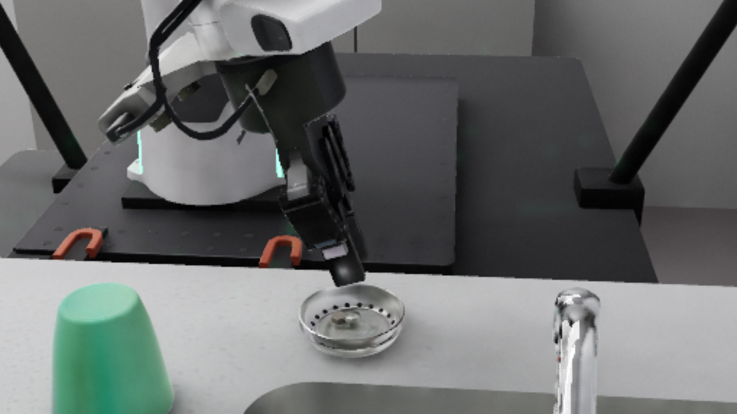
The distance from the camera to the point at (533,237) is 101.9 cm.
Measured point to point, the tap spout near (571,322) and the drain strainer near (360,320) are 27.5 cm apart.
As for the tap spout near (571,322) and the green cup near (91,375), the farther away is the green cup.
The range from the camera to the point at (52,232) is 96.3 cm.
From where the picture was taken, the point at (120,207) is about 101.4 cm away.
The distance between the lens and the point at (31,32) is 229.1 cm.
Of the two, the drain strainer near (360,320) and the point at (421,153), the farther is the point at (421,153).
The camera's distance to the point at (155,393) comes out to 62.5 cm.
